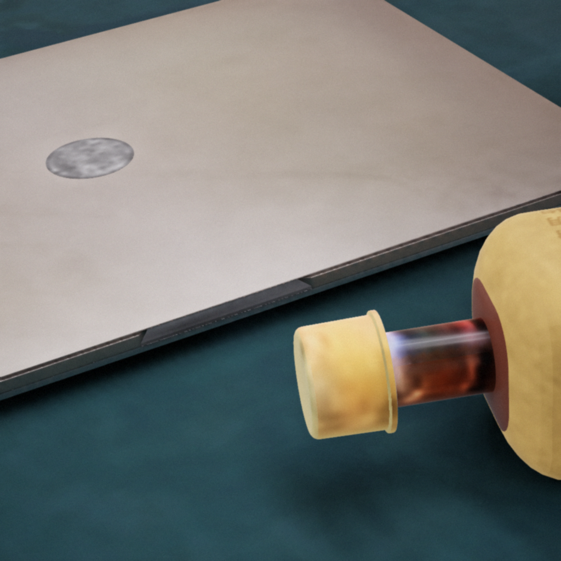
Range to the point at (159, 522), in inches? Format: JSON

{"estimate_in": 17.5}

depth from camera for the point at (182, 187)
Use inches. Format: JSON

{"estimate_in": 22.3}

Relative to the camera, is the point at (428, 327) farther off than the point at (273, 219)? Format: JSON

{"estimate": false}

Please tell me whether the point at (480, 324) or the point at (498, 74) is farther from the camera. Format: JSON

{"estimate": "point at (498, 74)"}

